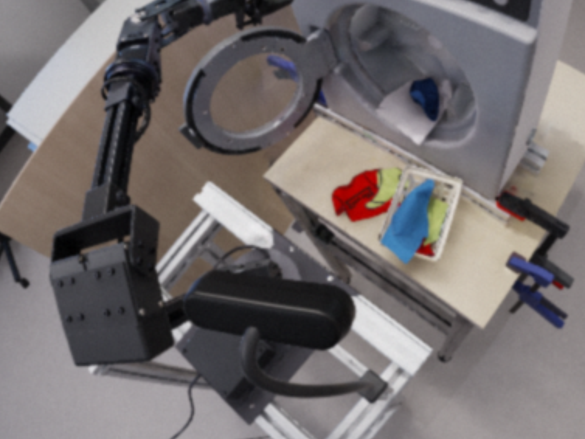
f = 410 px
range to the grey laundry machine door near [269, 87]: 0.610 m.
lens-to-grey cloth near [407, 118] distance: 0.646 m.
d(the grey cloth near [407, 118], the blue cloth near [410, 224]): 0.175 m.
